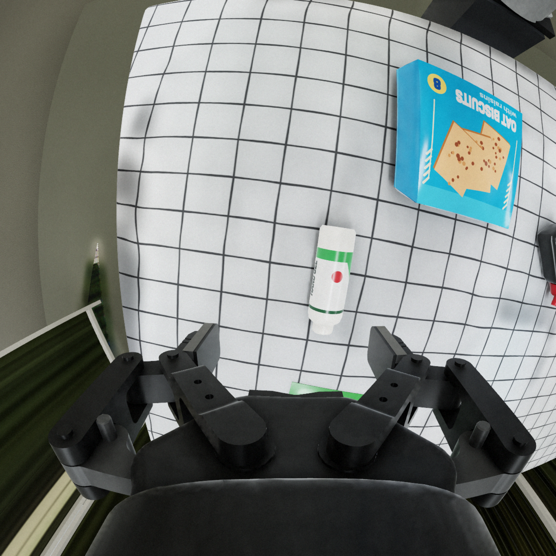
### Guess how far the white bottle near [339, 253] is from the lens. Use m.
0.231 metres

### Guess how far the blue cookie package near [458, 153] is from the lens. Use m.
0.194 metres

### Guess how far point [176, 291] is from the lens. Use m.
0.280 metres

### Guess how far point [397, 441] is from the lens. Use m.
0.060 metres

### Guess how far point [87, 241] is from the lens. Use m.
1.005 metres

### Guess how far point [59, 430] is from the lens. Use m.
0.051 metres

